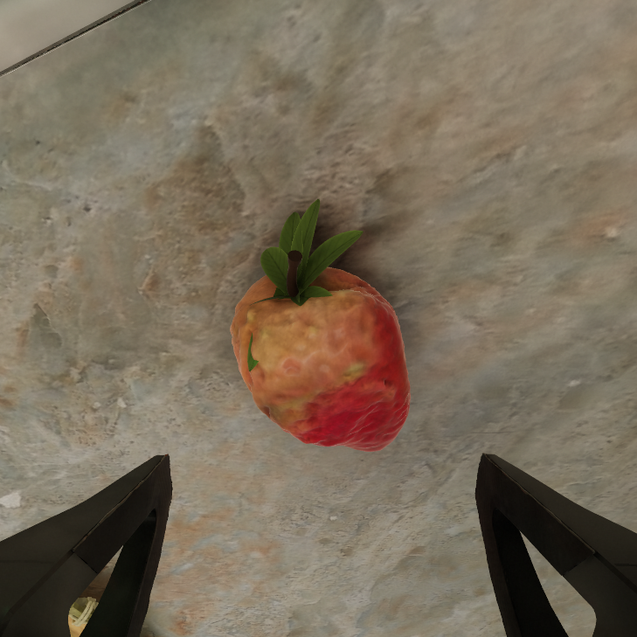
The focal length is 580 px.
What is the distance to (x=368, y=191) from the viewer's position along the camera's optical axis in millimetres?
190

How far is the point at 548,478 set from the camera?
261mm

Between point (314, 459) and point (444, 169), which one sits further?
point (314, 459)

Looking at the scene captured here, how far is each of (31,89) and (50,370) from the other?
4.06 inches

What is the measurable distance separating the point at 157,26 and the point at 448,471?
0.672 ft

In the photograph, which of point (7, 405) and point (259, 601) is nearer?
point (7, 405)

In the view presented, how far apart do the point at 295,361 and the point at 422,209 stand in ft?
0.233

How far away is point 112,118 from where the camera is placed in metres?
0.175

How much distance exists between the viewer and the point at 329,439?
177 millimetres

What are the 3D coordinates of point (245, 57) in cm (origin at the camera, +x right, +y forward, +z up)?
(-2.1, 16.7, 7.6)

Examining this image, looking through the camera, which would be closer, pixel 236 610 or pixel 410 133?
pixel 410 133

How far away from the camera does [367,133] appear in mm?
180

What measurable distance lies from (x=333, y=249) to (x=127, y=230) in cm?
7.2

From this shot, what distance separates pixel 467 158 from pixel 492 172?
0.010 metres

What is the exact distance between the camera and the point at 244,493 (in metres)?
0.259

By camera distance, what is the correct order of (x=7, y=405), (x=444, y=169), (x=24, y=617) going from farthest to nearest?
(x=7, y=405), (x=444, y=169), (x=24, y=617)

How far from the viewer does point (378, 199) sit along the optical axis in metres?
0.191

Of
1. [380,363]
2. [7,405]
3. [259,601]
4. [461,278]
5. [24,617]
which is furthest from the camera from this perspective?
[259,601]

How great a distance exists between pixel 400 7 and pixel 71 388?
0.582ft

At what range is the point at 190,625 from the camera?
0.309 m

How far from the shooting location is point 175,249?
197 millimetres

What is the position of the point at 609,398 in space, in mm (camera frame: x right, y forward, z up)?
(119, 239, -33)

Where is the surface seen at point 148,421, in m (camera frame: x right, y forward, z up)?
(-0.069, 0.236, -0.042)
